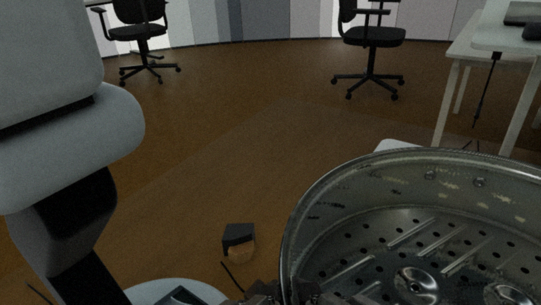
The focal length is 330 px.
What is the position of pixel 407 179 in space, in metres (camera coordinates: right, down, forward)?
(0.143, 0.028, 0.345)

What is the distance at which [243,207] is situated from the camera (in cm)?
171.0

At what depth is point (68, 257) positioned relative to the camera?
624 millimetres

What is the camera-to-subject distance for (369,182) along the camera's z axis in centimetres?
33.6

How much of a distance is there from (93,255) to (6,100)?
578mm

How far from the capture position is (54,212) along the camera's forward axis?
1.469ft

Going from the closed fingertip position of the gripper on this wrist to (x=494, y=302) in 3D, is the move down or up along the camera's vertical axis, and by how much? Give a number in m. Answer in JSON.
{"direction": "down", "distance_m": 0.038}

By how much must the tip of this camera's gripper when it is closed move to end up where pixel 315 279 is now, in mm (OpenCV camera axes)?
(30, 26, 72)

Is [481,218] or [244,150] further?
[244,150]

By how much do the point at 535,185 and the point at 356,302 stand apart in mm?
274

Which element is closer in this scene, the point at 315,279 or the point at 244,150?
the point at 315,279

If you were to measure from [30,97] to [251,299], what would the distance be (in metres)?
0.357

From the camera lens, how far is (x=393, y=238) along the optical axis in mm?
328

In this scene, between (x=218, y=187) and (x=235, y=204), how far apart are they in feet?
0.610

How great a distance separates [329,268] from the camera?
0.982ft

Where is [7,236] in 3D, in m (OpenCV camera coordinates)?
(-1.278, 0.409, 1.594)

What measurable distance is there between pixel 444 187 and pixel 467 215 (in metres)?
0.042

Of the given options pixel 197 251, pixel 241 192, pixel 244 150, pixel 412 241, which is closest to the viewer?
pixel 412 241

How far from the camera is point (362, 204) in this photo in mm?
349

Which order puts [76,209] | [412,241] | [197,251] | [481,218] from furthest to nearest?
1. [197,251]
2. [76,209]
3. [481,218]
4. [412,241]

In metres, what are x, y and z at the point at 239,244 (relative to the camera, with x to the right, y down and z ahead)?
(-0.133, 0.398, 1.417)

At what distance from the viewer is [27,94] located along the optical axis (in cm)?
35.5

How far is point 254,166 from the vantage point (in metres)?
2.023

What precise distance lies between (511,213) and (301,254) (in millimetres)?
217

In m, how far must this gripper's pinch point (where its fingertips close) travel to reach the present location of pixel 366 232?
0.146

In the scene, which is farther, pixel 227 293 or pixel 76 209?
pixel 227 293

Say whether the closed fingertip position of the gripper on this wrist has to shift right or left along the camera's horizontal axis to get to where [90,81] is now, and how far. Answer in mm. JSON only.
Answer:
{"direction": "left", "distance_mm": 234}
